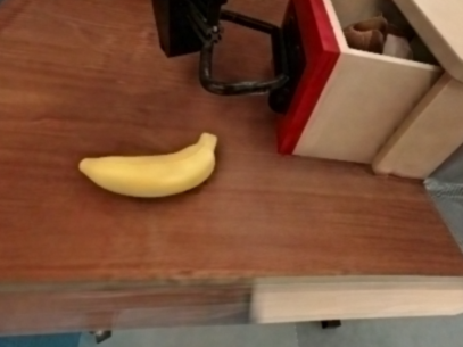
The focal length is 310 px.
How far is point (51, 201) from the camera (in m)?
0.162
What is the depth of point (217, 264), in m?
0.161
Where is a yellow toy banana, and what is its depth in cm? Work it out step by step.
Pixel: (178, 172)
Endpoints: (96, 183), (214, 158)
Apparent size = √((214 − 96)² + (183 − 158)²) = 121 px
True size ≈ 6.4 cm
Depth = focal length × true size ÷ apparent size = 310 × 6.4 ÷ 121 = 16.4 cm
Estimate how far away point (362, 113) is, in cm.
19.2
